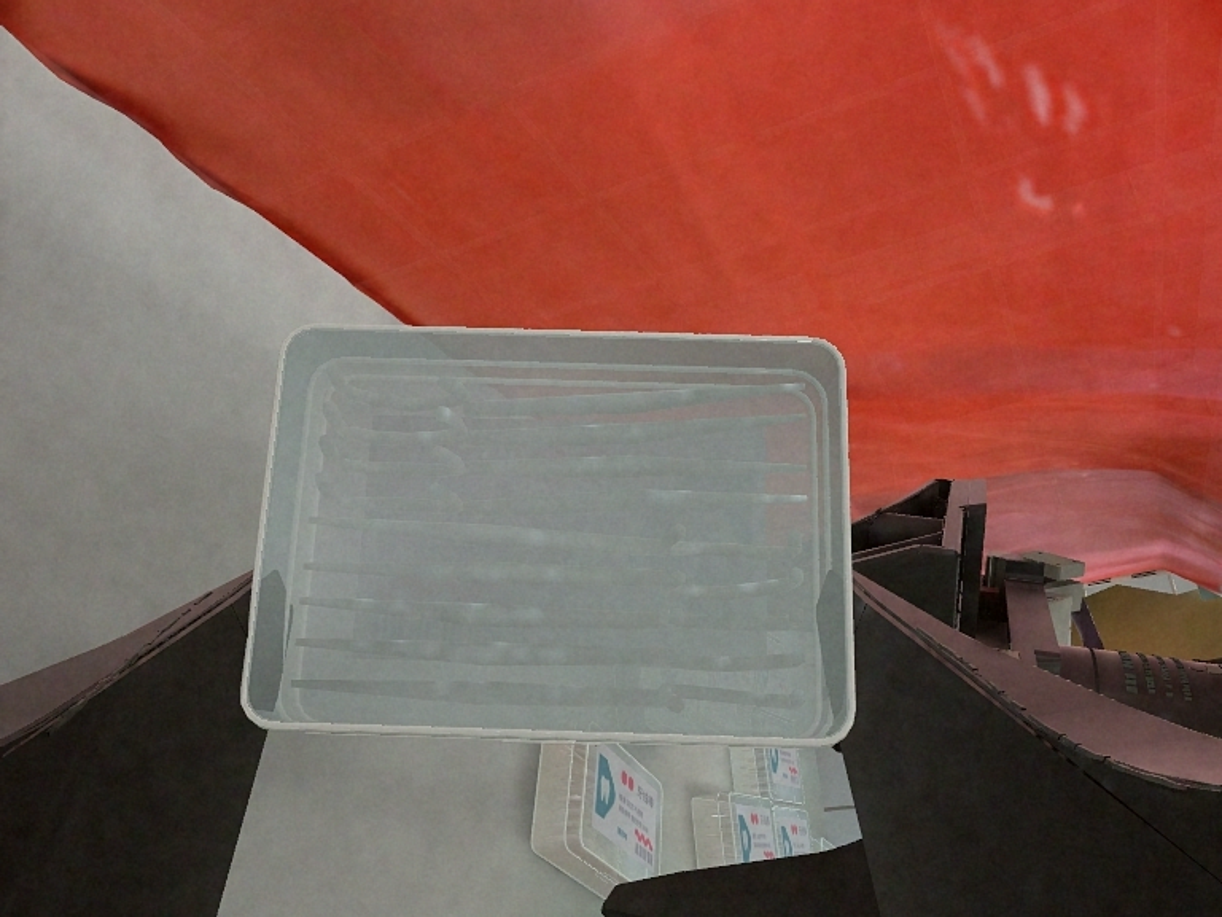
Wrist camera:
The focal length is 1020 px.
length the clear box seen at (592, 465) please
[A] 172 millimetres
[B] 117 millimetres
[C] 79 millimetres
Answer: [C] 79 millimetres
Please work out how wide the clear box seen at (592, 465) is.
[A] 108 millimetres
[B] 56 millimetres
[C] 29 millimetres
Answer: [B] 56 millimetres
